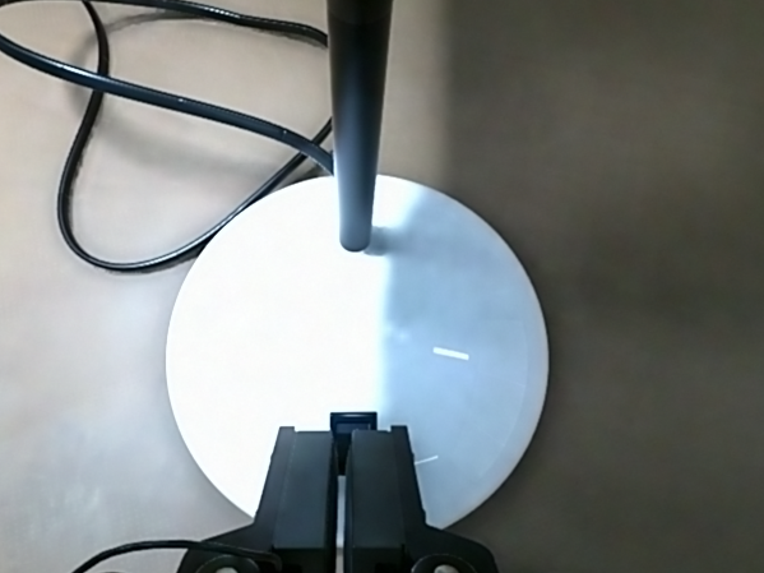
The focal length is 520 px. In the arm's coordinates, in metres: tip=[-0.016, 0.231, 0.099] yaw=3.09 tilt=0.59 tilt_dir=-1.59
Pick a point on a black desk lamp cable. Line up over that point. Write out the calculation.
Black desk lamp cable: at (309, 148)
Spot straight below the gripper: (344, 462)
Gap right in the image ≈ -0.013 m
Gap up in the image ≈ 0.106 m
Image right, in the arm's axes = (cos(yaw), sin(yaw)) = (cos(3.09), sin(3.09)) = (-0.999, 0.052)
Image up, in the arm's axes = (-sin(yaw), cos(yaw)) = (-0.052, -0.999)
Move = gap right × image right + gap up × image up = -0.013 × (-0.999, 0.052) + 0.106 × (-0.052, -0.999) = (0.007, -0.107) m
Target = tip + move = (-0.016, 0.231) + (0.007, -0.107) = (-0.009, 0.124) m
Length of the move = √(0.007² + (-0.107)²) = 0.107 m
Lined up to begin with (within 0.02 m)? 0.107 ≥ 0.02, so no
